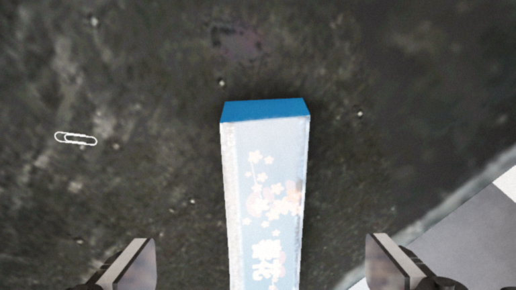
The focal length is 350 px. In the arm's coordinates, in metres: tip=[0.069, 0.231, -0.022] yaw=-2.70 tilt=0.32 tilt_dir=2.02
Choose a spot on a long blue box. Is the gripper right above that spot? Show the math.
Long blue box: at (263, 188)
Where the gripper would land: (258, 174)
Error right in the image: about 0.003 m
Error up in the image: about -0.010 m
Image right, in the arm's axes = (cos(yaw), sin(yaw)) = (cos(-2.70), sin(-2.70)) = (-0.904, -0.427)
Image up, in the arm's axes = (-sin(yaw), cos(yaw)) = (0.427, -0.904)
Move = error right * image right + error up * image up = 0.003 * (-0.904, -0.427) + (-0.010) * (0.427, -0.904) = (-0.007, 0.008) m
New position = tip + move = (0.069, 0.231) + (-0.007, 0.008) = (0.062, 0.239) m
Distance to move = sqrt((-0.007)^2 + 0.008^2) = 0.011 m
Lined up (within 0.02 m)? 0.011 < 0.02, so yes
